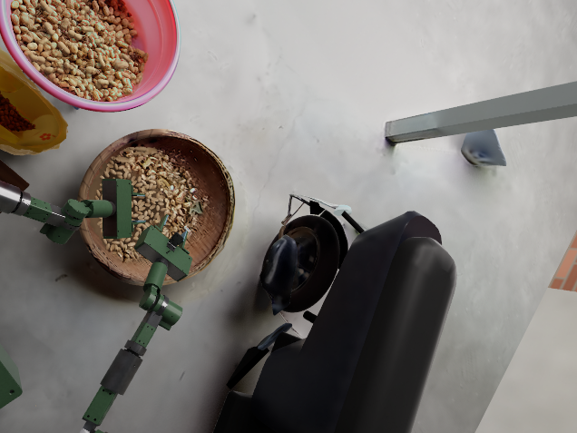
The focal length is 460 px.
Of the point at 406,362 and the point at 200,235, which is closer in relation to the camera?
the point at 406,362

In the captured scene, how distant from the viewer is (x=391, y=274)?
1283mm

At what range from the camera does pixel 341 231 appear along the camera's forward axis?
63.07 inches

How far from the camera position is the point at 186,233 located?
4.449 feet

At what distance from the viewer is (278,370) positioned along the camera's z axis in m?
1.427

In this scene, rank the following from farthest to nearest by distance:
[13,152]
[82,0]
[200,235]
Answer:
[200,235], [13,152], [82,0]

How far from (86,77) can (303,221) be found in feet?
2.870

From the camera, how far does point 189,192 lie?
5.305 feet

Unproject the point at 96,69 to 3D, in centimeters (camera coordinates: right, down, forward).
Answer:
(-46.4, -35.5, 111.4)

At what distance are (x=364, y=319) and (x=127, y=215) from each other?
0.697 m

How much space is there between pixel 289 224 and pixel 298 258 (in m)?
0.178

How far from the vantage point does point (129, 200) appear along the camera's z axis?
1226 millimetres

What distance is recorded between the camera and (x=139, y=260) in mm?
1519

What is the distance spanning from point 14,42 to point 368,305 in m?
1.056

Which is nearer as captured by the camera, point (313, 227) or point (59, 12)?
point (59, 12)

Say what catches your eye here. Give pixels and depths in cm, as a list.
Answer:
- black scooter [387,315]: 123.3 cm
- round brown basket [224,195]: 162.5 cm
- pink plastic basin [161,35]: 119.4 cm

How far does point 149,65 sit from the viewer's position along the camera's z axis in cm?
122.3

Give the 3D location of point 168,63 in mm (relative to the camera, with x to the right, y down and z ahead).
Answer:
(-300, -381, 1156)
